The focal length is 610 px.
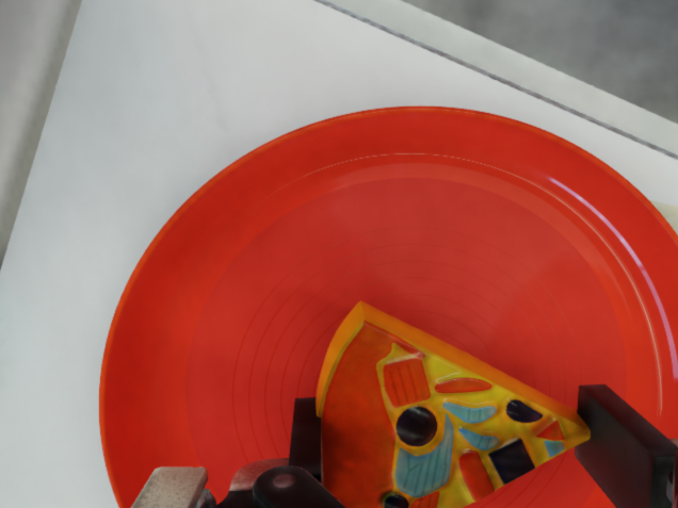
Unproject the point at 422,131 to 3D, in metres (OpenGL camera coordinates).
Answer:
(0.024, 0.035, -0.173)

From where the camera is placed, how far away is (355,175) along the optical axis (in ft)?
0.60

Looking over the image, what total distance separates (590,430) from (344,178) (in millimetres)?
97

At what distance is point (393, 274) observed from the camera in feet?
0.62

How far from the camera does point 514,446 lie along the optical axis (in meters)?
0.15

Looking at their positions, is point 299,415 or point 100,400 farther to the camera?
point 100,400

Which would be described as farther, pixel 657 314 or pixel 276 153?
pixel 657 314

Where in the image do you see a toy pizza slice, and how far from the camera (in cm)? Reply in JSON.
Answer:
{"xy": [446, 435], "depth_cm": 14.8}

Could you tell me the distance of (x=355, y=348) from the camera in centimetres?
14.4

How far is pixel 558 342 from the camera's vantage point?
193 millimetres

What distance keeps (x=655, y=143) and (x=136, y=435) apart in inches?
7.16

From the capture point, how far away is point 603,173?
165mm

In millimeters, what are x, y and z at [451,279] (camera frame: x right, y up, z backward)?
(35, -8, -189)

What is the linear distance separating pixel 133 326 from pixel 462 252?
101mm

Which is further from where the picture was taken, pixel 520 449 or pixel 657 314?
pixel 657 314

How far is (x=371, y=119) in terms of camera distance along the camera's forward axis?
163 millimetres

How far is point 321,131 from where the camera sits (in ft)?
0.54

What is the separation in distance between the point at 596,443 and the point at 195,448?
4.85 inches
